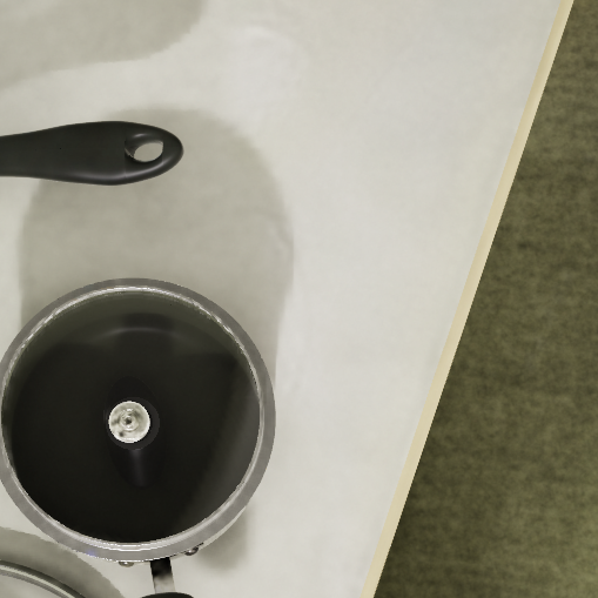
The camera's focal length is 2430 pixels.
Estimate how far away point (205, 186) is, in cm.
139.0
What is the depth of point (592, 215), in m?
1.836
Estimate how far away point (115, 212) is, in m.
1.389
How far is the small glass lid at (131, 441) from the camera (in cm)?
128.8
